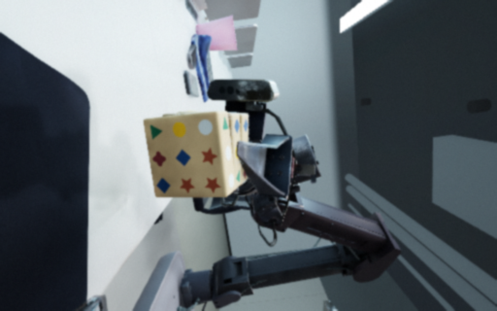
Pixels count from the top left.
[request] Tell me how far the end effector's fingertips are from the wooden cube at <183, 144>. Answer in inches.
[reply] The wooden cube at <183, 144> sits 4.4 inches from the gripper's fingertips.
[request] From the camera, how far is the spot at <260, 209>? Answer in inches.
[reply] The estimated depth of the spot at <260, 209> from the camera is 15.0 inches.
[request] Before approaching the spot at <1, 58>, how far must I move horizontally and vertically to be lined up? Answer in inches.
[reply] For the TCP to aim directly at the spot at <1, 58>, the required in-plane correction is 7.0 inches to the left and 3.7 inches up.
[request] Am I, at my fingertips, closer than 5.3 inches to the spot at <67, 237>?
[reply] No
